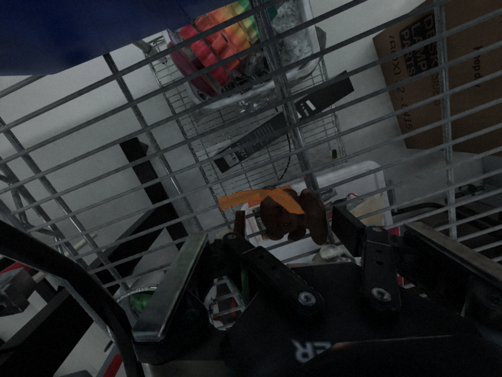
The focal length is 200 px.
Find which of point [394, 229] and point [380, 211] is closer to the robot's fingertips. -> point [380, 211]
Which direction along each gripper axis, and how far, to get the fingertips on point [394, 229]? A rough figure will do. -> right: 27 cm, then down: 14 cm, then forward: 21 cm
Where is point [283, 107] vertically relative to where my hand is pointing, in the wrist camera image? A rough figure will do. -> up: 9 cm
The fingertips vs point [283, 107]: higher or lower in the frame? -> lower
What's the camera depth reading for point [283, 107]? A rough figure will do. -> 18 cm
